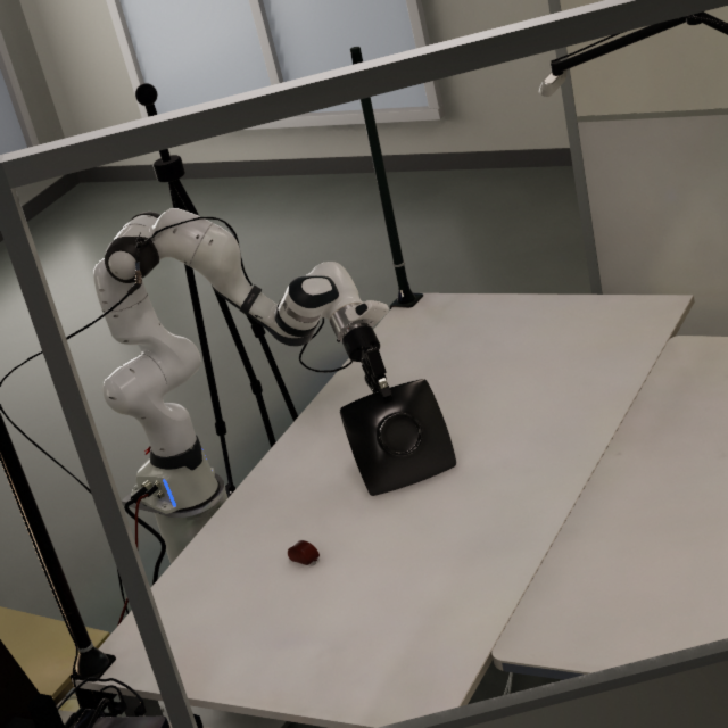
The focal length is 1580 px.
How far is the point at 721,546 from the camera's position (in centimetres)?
299.8

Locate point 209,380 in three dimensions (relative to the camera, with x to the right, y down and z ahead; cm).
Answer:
(-45.4, 4.9, 464.5)

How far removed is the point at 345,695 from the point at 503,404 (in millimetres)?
1002

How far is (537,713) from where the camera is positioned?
2283mm

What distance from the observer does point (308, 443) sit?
368.6cm

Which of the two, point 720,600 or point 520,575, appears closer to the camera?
point 720,600

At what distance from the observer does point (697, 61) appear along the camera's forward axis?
4.072m

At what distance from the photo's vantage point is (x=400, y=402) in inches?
134.70

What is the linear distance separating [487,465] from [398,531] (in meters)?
0.276

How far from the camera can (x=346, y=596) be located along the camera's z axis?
122.77 inches

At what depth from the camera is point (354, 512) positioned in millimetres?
3380

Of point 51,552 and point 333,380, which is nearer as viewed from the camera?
point 51,552

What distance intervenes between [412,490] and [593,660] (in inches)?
28.63

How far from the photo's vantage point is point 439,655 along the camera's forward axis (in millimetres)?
2892

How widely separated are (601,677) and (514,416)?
4.406 ft

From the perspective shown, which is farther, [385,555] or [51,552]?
[385,555]

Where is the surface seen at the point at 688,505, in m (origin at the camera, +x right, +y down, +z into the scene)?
(0.645, 0.281, 3.136)
